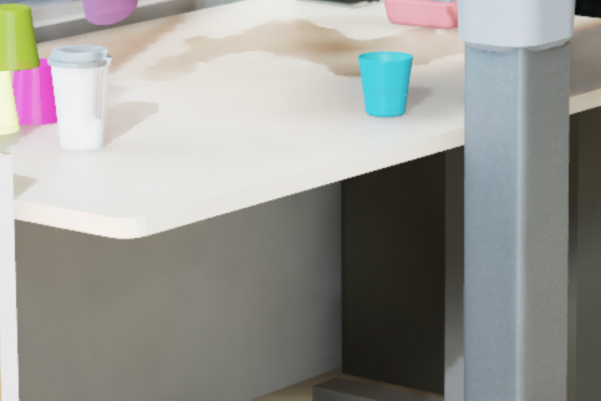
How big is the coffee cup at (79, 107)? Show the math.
Real span ≈ 14.0 cm
Opposite edges: (79, 44), (79, 150)
Span in the image = 150 − 44 = 106 px
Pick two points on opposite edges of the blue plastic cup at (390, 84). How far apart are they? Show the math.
Real span ≈ 6.5 cm
Opposite edges: (362, 84), (409, 84)
Span in the image = 409 − 362 = 47 px
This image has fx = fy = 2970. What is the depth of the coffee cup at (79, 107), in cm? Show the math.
Distance from the camera = focal length × real span / span in the image = 2970 × 14.0 / 106 = 392.3 cm
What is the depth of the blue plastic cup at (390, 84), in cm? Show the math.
Distance from the camera = focal length × real span / span in the image = 2970 × 6.5 / 47 = 410.7 cm
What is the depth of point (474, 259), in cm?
400.9
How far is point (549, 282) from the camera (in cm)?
402.1
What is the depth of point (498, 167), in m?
3.959
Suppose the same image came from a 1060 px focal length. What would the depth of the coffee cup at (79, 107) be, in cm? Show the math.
Distance from the camera = focal length × real span / span in the image = 1060 × 14.0 / 106 = 140.0 cm
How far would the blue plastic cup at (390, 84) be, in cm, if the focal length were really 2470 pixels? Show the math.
Distance from the camera = focal length × real span / span in the image = 2470 × 6.5 / 47 = 341.6 cm
